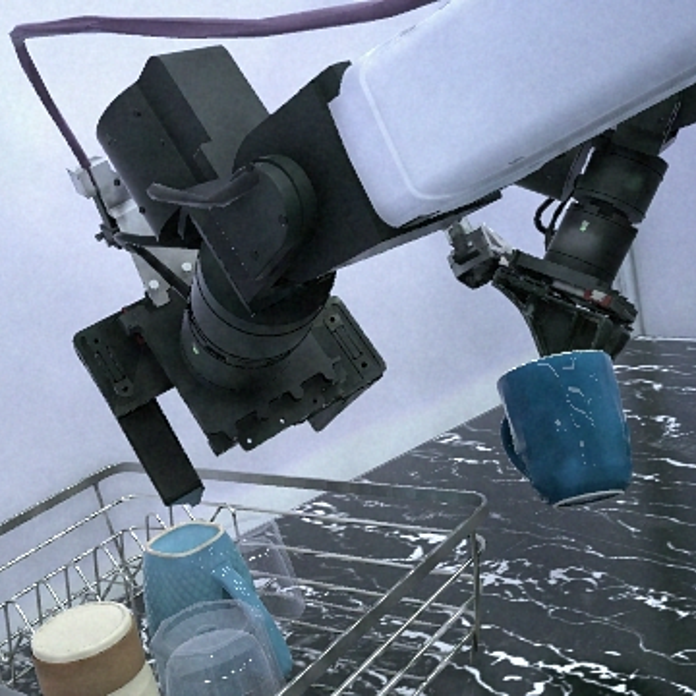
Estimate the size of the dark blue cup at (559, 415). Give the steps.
Physical size: about 11.8 cm
Endpoints: (545, 357), (583, 506)
Size in the image = sqrt((583 - 545)^2 + (506 - 357)^2) = 154 px
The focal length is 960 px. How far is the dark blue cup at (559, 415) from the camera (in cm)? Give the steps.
Distance = focal length * physical size / size in the image = 960 * 11.8 / 154 = 73.6 cm
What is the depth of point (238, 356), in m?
0.425
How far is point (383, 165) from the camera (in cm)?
30.2
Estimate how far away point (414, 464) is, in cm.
106.1
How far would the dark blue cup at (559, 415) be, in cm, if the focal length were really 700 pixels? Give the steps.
Distance = focal length * physical size / size in the image = 700 * 11.8 / 154 = 53.6 cm
